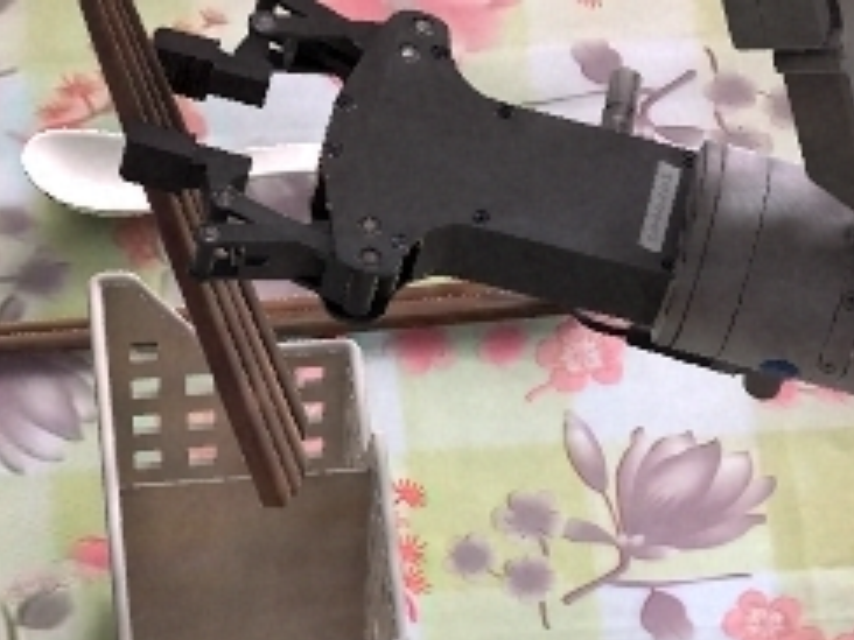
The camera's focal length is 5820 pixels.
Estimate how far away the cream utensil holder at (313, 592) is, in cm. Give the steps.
True size ≈ 8.7 cm
Opposite edges: (112, 606), (402, 581)
Size in the image = √((402 - 112)² + (606 - 581)²) = 291 px
Distance from the camera = focal length · true size / size in the image = 5820 · 8.7 / 291 = 174.0 cm
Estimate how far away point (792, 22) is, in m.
1.46
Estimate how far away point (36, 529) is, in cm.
193.7
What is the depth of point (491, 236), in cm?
154.6
